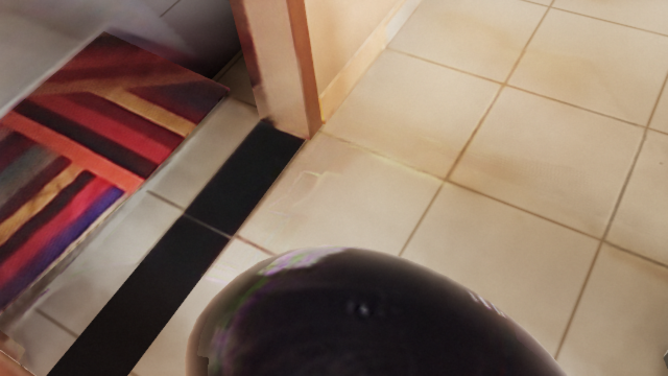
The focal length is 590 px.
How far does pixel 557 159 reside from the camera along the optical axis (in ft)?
3.835

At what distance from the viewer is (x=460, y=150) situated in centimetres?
120.6

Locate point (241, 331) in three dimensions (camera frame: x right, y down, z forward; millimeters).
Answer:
(-70, 109, 447)

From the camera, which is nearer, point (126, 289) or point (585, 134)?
point (126, 289)

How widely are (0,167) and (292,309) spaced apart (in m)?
1.120

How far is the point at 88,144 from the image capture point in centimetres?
131.3

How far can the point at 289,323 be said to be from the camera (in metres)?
0.428

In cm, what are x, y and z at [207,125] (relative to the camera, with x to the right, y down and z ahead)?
(-28.5, -13.9, 132.2)

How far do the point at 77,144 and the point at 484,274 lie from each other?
0.918 metres

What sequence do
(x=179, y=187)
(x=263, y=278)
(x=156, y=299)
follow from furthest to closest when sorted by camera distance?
(x=179, y=187)
(x=156, y=299)
(x=263, y=278)

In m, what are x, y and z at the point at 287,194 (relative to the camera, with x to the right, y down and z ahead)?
(-0.093, 0.014, 1.182)

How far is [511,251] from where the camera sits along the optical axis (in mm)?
1055

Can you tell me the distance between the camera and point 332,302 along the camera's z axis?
0.432 metres

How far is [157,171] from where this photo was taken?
125.3 centimetres

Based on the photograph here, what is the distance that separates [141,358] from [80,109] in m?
0.669

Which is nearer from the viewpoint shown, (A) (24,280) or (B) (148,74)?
(A) (24,280)

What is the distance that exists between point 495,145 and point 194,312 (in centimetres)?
67.3

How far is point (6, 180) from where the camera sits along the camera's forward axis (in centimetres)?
127.2

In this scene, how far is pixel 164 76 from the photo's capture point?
1428 millimetres

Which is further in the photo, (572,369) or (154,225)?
(154,225)

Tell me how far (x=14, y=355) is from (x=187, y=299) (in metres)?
0.296

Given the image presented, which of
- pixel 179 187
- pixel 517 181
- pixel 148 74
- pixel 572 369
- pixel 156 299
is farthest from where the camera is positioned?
pixel 148 74

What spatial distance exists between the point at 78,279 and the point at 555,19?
121.2 cm
